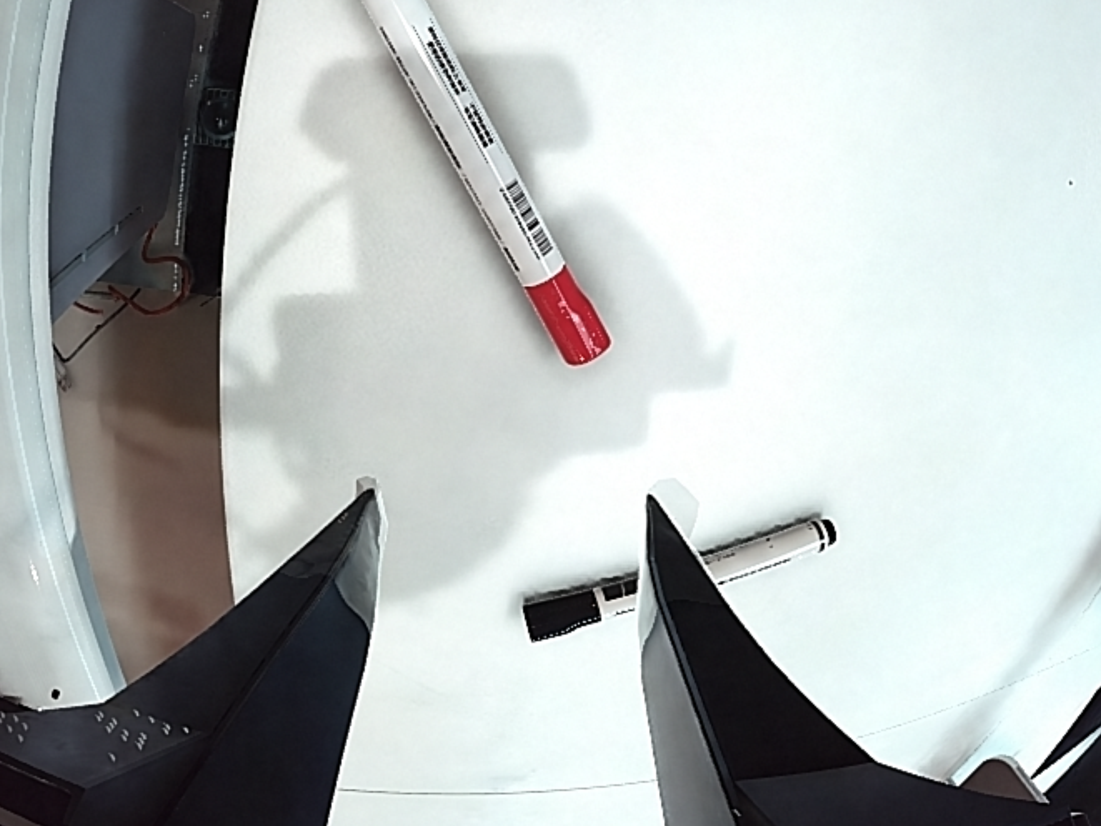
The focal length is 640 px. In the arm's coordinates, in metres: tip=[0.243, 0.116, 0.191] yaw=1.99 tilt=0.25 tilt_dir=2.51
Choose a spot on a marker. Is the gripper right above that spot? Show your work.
Marker: at (408, 30)
Where the gripper would land: (467, 318)
Offset right in the picture ≈ -0.015 m
Offset up in the picture ≈ 0.089 m
Picture right, in the arm's axes = (cos(yaw), sin(yaw)) = (cos(1.99), sin(1.99)) = (-0.407, 0.913)
Picture up, in the arm's axes = (-sin(yaw), cos(yaw)) = (-0.913, -0.407)
Move = offset right × picture right + offset up × picture up = -0.015 × (-0.407, 0.913) + 0.089 × (-0.913, -0.407) = (-0.075, -0.050) m
Target = tip + move = (0.243, 0.116) + (-0.075, -0.050) = (0.168, 0.066) m
Length of the move = √((-0.075)² + (-0.050)²) = 0.090 m
Lined up (within 0.02 m)? 0.090 ≥ 0.02, so no
